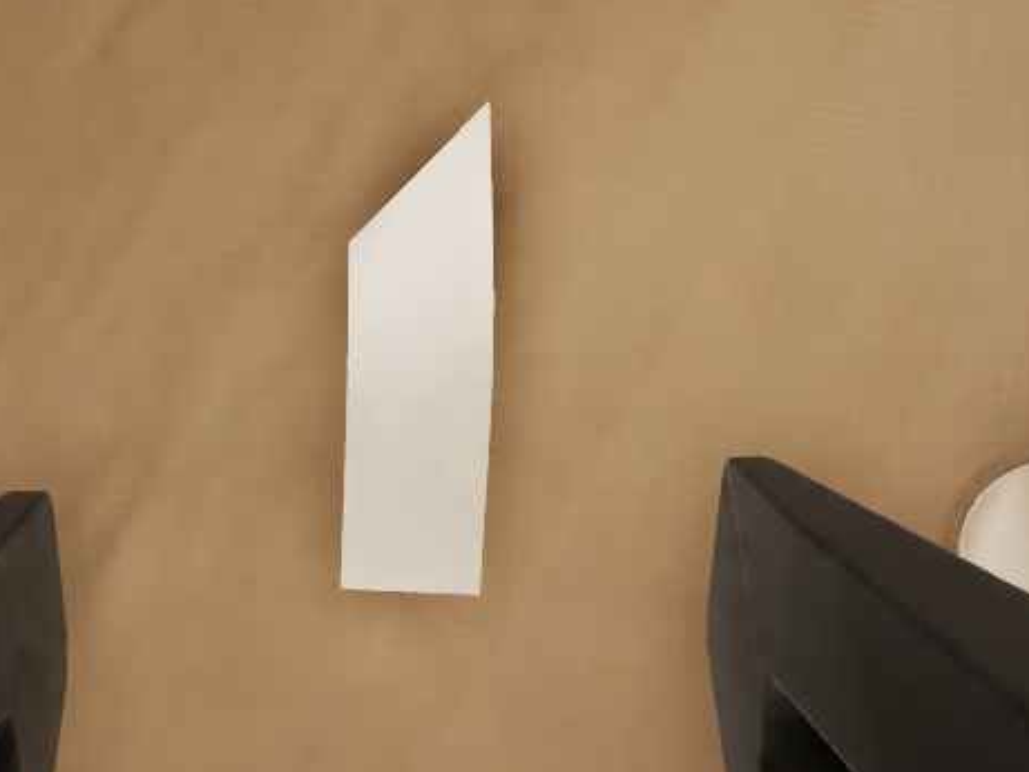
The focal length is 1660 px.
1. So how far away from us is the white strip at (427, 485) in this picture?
0.134 m
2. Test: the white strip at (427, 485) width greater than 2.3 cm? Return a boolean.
false
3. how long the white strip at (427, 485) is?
0.034 m
